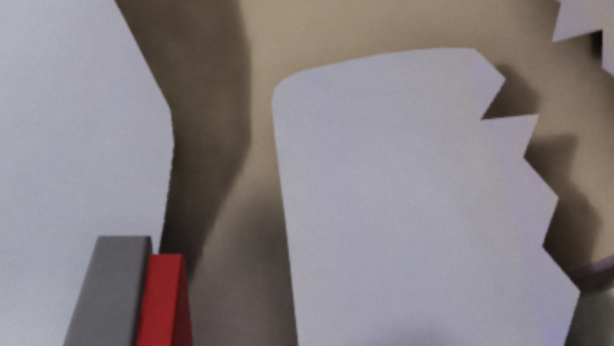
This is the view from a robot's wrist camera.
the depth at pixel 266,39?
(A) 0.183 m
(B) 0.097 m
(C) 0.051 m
(A)
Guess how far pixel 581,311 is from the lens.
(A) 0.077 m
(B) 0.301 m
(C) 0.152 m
(C)
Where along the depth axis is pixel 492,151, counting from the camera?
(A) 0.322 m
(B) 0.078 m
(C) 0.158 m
(C)
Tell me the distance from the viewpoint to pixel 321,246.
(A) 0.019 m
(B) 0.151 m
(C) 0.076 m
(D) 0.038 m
(B)
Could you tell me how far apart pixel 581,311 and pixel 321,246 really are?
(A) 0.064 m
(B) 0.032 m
(B)
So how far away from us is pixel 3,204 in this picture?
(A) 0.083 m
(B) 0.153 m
(B)
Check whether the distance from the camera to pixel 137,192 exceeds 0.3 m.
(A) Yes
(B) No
(B)
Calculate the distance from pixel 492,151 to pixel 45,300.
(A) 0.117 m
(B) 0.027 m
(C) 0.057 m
(C)
